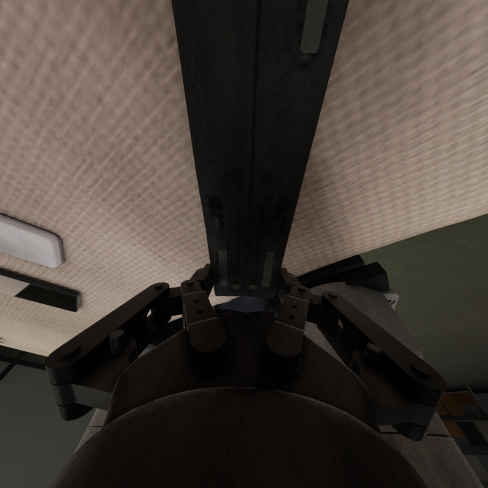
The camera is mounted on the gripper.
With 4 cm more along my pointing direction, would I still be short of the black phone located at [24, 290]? yes
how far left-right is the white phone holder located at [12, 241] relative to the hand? It comes to 29.3 cm left.
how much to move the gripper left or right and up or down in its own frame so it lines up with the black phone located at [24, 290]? Go 37.9 cm left and 7.7 cm down.
